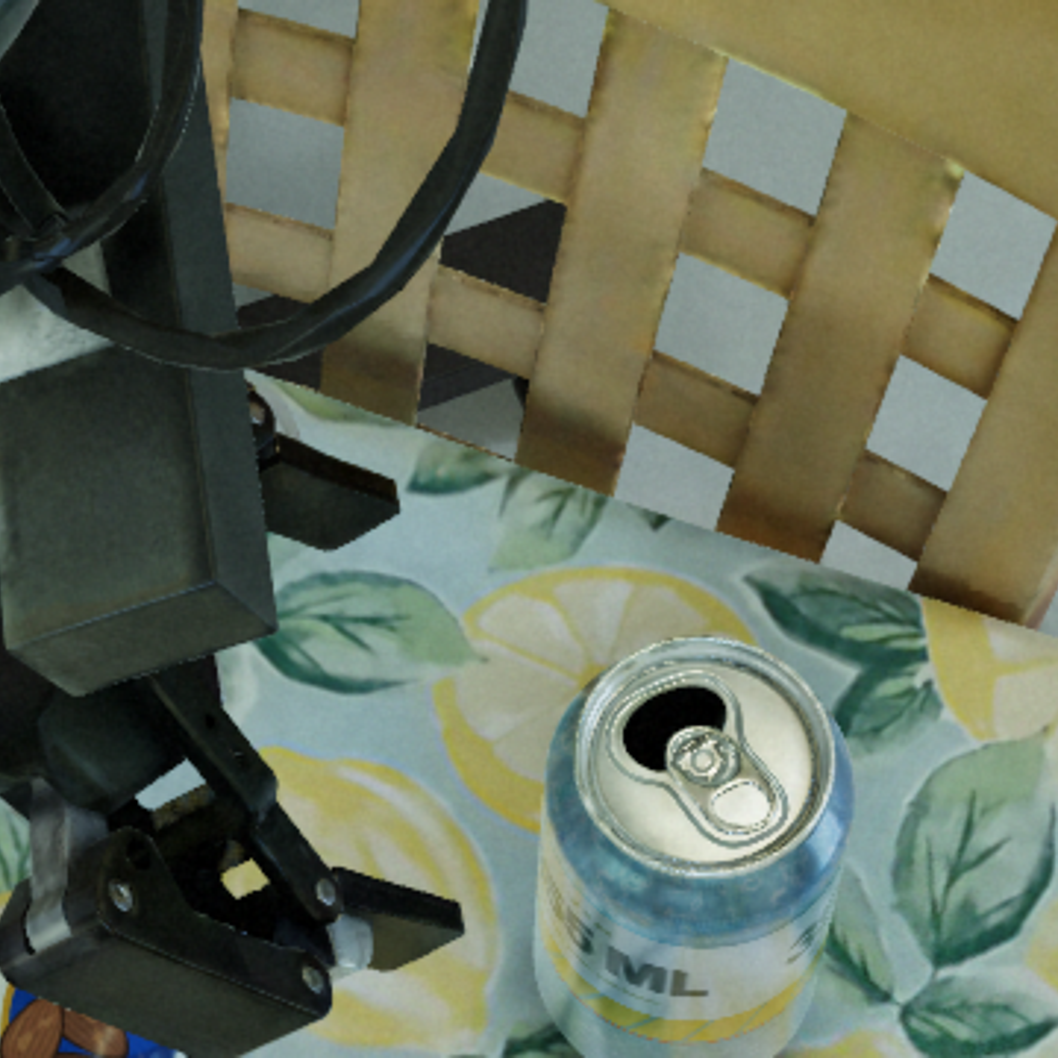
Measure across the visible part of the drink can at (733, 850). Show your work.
Real span ≈ 6.4 cm
Edge pixels: (541, 840), (846, 857)
Span in pixels = √((846 - 541)² + (857 - 840)²) = 305 px
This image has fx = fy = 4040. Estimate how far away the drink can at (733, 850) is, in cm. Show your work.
Depth = focal length × real span / span in pixels = 4040 × 6.4 / 305 = 84.8 cm
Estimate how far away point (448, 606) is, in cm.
98.1
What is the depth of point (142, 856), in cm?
70.2
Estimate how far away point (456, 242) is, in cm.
179.2
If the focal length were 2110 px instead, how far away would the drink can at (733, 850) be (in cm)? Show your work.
Depth = focal length × real span / span in pixels = 2110 × 6.4 / 305 = 44.3 cm
